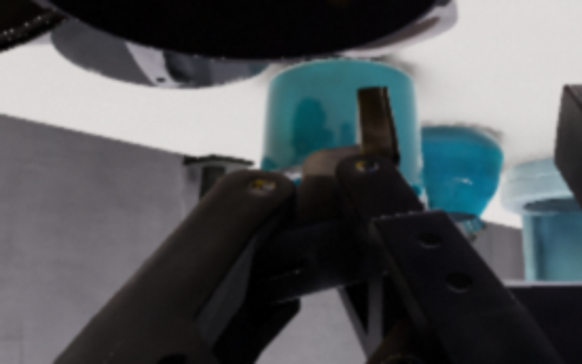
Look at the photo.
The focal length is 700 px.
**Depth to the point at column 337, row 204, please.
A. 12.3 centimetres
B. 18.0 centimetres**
A

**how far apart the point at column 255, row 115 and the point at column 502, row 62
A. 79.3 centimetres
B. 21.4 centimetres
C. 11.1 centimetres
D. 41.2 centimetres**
B

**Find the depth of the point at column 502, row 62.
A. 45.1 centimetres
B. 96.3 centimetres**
A

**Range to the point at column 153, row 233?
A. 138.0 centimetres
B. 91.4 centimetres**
B

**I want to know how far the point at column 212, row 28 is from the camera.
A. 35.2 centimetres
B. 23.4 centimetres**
B

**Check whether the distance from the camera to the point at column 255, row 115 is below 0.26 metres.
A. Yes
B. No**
B

